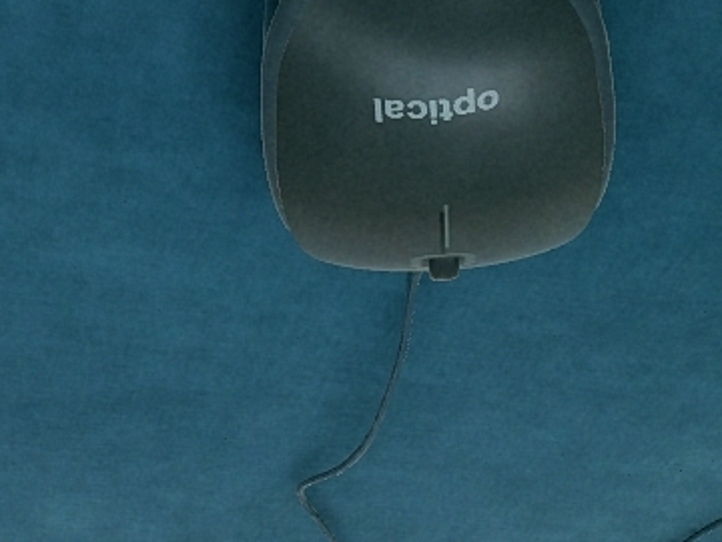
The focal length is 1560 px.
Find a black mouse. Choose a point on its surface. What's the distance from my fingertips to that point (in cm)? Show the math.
Where the fingertips would meet: at (400, 458), depth ≈ 13.7 cm
Black mouse: at (372, 83), depth ≈ 25.1 cm
Ahead = object depth - fingertip depth = 25.1 - 13.7 = 11.4 cm
Right of the fingertips ≈ 0.6 cm
Down from the fingertips ≈ -4.7 cm
Straight-line distance = √(ahead² + right² + down²) = √(11.4² + 0.6² + (-4.7)²) = 12.3 cm
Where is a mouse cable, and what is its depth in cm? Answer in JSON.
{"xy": [366, 444], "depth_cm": 39.4}
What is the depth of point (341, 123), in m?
0.26
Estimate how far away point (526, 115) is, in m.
0.26
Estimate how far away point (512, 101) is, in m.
0.25
